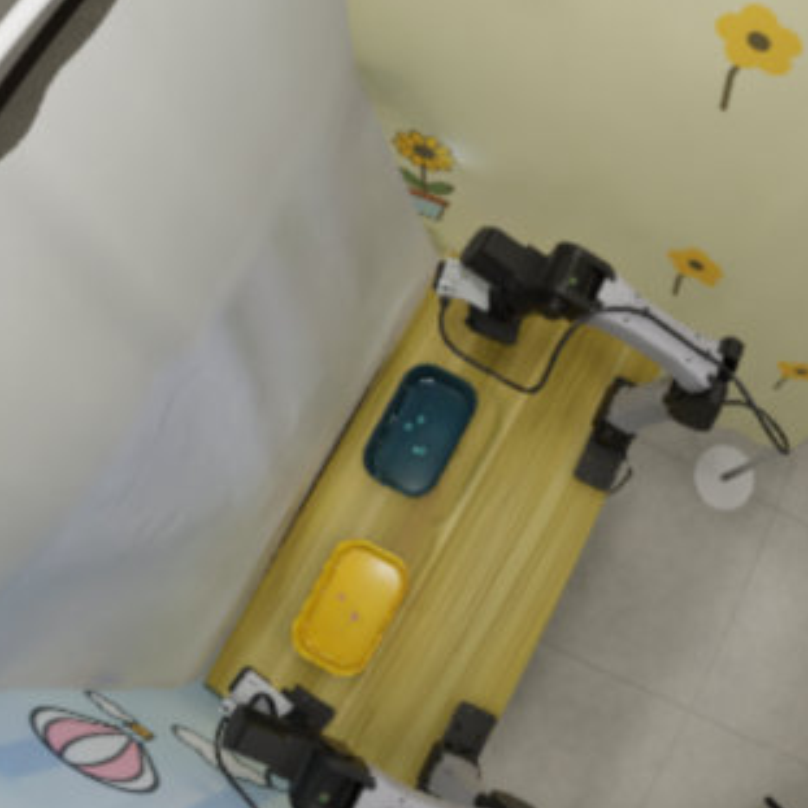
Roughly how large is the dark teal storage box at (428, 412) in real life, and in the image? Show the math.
True span ≈ 22.5 cm
Edge pixels: (389, 487), (451, 371)
Apparent span = √((451 - 389)² + (487 - 371)²) = 132 px
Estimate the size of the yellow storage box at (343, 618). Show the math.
True span ≈ 22.3 cm
Edge pixels: (319, 664), (381, 548)
Apparent span = √((381 - 319)² + (664 - 548)²) = 132 px
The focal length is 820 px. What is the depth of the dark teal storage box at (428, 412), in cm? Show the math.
Distance from the camera = focal length × true span / apparent span = 820 × 22.5 / 132 = 139.8 cm
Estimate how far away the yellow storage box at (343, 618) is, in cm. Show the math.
Distance from the camera = focal length × true span / apparent span = 820 × 22.3 / 132 = 138.5 cm
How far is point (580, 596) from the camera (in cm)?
205.1
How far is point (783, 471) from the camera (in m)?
2.067
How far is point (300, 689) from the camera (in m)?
0.981
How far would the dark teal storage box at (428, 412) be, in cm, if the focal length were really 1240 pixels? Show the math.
Distance from the camera = focal length × true span / apparent span = 1240 × 22.5 / 132 = 211.4 cm
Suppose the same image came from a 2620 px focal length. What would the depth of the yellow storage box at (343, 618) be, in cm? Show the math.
Distance from the camera = focal length × true span / apparent span = 2620 × 22.3 / 132 = 442.6 cm
